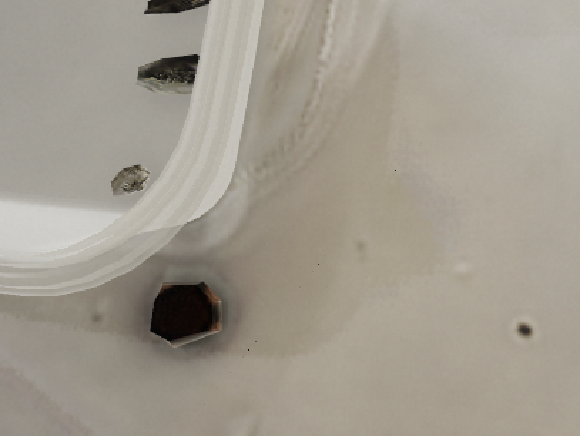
[request] Point (208, 325) is how far from the camera? Tell me briefly.
[reply] Roughly 0.238 m.
[request] Depth estimate for point (181, 59), please. Tell me briefly.
[reply] Approximately 0.250 m.
[request] How far into the scene is point (177, 328), counting from the camera? Tell me briefly.
[reply] 0.238 m or so.
[request] How far away from the viewer does the dark brown chunk at (183, 304) sit? Tell me briefly.
[reply] Roughly 0.239 m from the viewpoint.
[request] In this picture, how far from the camera is point (158, 83)? Tell me briefly.
[reply] It's about 0.250 m away.
[request] What's the depth to point (177, 336)? Tell me briefly.
[reply] That's 0.238 m.
